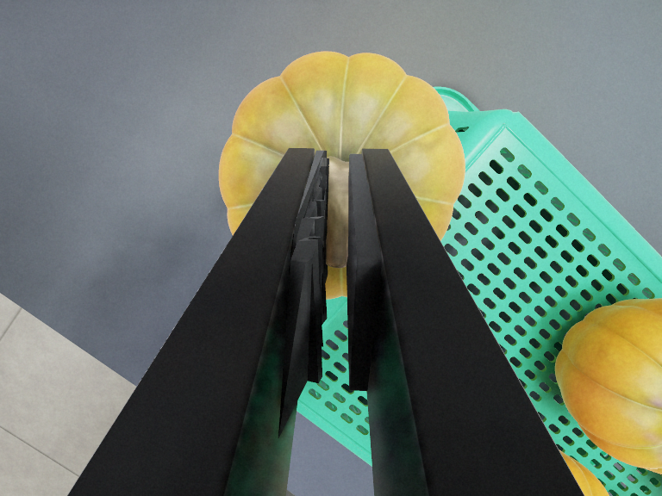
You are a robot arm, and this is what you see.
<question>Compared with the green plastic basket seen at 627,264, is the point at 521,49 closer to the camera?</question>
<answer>no</answer>
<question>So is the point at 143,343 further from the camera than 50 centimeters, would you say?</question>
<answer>no</answer>
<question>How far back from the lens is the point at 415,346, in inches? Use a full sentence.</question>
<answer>Looking through the camera, the point at 415,346 is about 1.0 inches away.</answer>
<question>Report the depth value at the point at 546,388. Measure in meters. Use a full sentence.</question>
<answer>From the lens, the point at 546,388 is about 0.288 meters away.</answer>
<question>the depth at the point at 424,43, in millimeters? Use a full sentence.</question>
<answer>The point at 424,43 lies at roughly 235 millimeters from the camera.</answer>
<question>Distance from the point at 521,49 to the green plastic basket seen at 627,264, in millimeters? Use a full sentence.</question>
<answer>In the real scene, the green plastic basket seen at 627,264 and the point at 521,49 are separated by 174 millimeters, point to point.</answer>
